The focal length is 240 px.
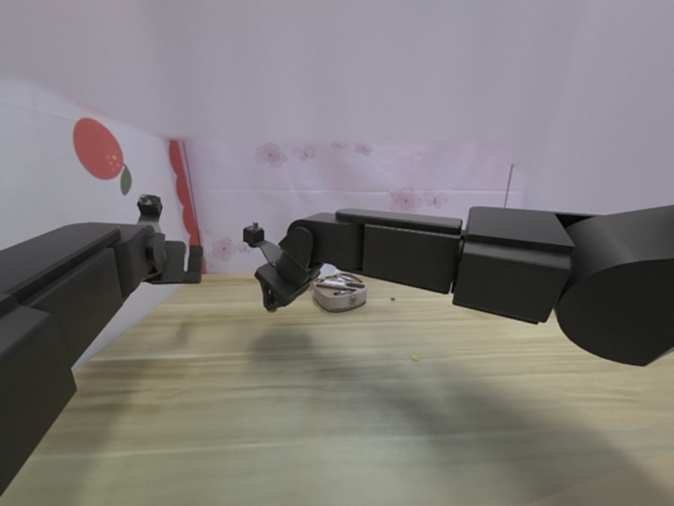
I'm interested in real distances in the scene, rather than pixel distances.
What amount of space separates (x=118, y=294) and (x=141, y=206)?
0.20m

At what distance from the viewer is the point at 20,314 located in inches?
4.77

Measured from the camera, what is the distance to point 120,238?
0.24 metres

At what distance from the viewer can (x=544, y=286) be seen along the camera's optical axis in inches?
7.80

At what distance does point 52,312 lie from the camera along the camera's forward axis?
0.15m

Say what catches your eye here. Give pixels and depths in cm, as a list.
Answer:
- sewing kit box [324, 294]: 51.6 cm

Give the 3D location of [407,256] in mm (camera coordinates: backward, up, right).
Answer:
(-261, -4, 78)

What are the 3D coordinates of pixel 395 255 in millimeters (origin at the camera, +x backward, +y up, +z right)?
(-267, -2, 66)

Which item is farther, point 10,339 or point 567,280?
point 567,280

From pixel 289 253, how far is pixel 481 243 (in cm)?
22.8

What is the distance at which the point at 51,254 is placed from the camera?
171 millimetres

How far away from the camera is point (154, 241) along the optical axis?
11.40 inches

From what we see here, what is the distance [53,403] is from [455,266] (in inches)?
12.08

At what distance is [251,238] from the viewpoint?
1.269 ft

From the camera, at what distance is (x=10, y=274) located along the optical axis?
0.465ft

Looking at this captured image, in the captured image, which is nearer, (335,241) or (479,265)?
(479,265)

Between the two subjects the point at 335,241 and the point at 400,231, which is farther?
the point at 335,241

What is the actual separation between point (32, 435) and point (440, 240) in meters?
0.30
